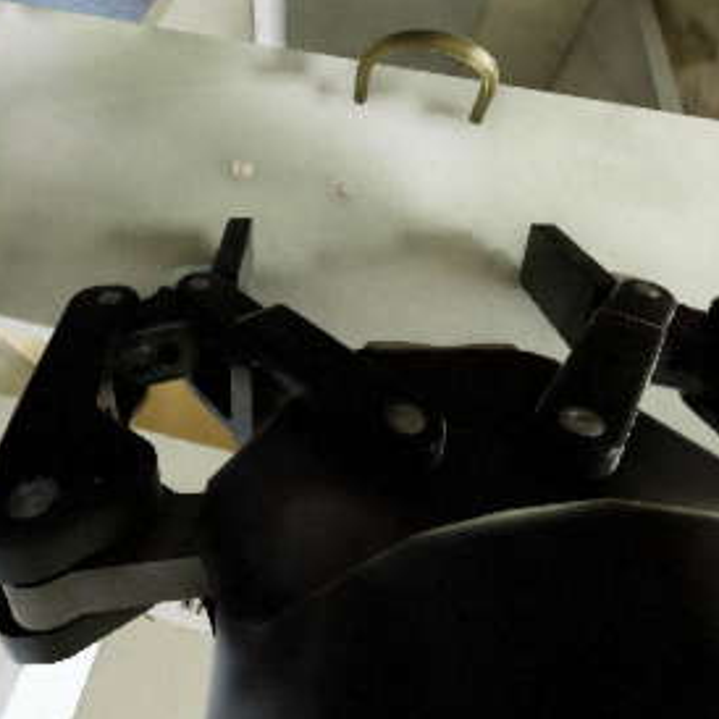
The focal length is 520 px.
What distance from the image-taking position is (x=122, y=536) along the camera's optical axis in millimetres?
75

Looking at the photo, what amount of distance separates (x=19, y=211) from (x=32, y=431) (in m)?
0.119

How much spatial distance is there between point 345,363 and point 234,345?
23 mm

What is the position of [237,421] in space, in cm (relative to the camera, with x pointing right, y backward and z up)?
(-2.7, -11.0, -0.9)

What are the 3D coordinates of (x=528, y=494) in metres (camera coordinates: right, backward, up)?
(0.021, -0.082, -0.015)

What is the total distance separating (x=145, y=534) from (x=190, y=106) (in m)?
0.164

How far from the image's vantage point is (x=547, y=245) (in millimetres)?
150

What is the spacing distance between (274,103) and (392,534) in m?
0.169

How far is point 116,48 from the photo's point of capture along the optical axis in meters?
0.182

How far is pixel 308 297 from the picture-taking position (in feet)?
0.522

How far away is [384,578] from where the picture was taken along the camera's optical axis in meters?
0.049

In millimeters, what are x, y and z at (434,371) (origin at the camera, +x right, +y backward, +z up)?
(12, -100, 1)

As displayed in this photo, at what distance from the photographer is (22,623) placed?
0.075 meters

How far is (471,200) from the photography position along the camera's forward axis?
179mm

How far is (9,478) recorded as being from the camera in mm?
70

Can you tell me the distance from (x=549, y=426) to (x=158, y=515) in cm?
5.8

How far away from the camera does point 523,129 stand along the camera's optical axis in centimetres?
19.4
